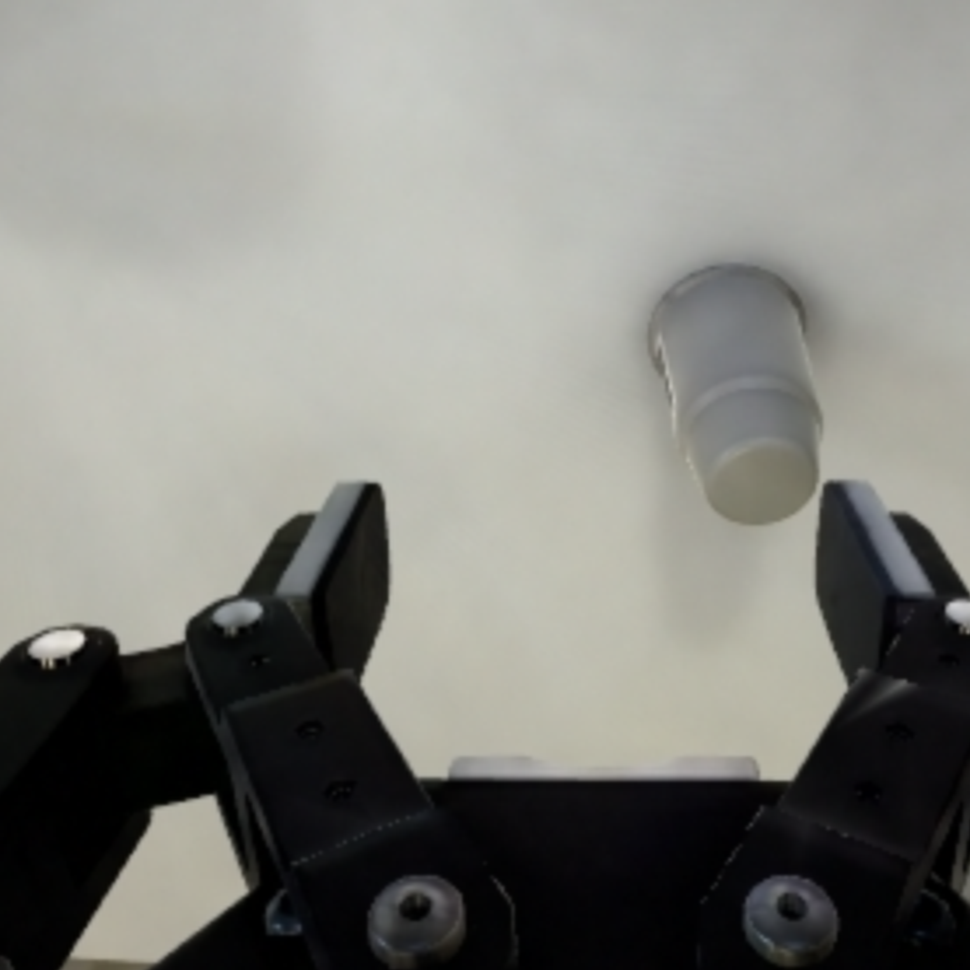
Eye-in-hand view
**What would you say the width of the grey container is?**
4cm

